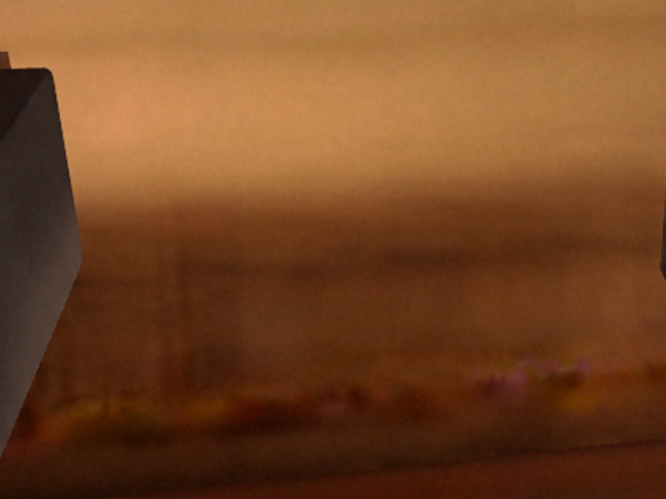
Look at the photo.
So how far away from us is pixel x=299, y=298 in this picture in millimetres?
169mm.
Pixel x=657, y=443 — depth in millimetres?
168mm.
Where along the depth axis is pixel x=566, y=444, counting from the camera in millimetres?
172mm.
